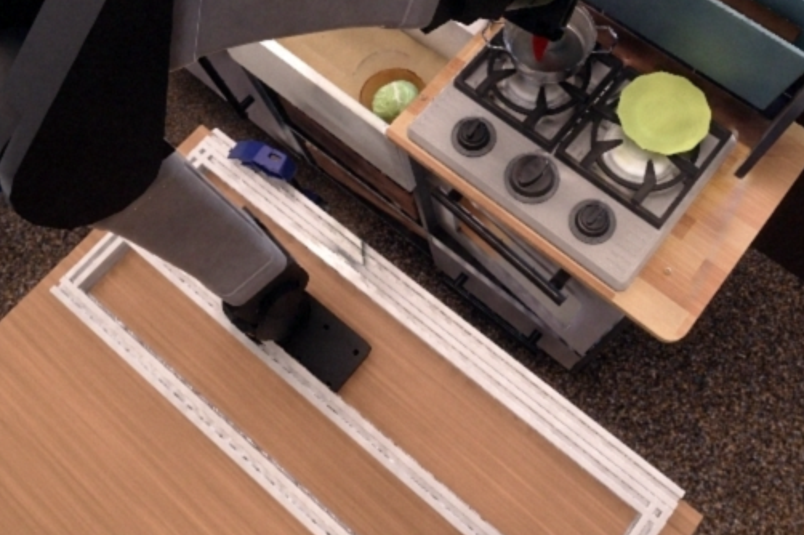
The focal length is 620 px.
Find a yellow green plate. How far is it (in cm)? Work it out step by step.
Pixel: (679, 111)
Endpoints: (620, 102), (709, 124)
Size in the image = √((709 - 620)² + (124 - 102)²) = 92 px
Real size ≈ 9.4 cm
Depth = focal length · real size / size in the image = 620 · 9.4 / 92 = 63.3 cm
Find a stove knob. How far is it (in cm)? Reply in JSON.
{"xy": [537, 168], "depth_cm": 63.9}
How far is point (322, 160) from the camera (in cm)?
117.8
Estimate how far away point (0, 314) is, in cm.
117.9
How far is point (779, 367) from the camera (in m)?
1.130
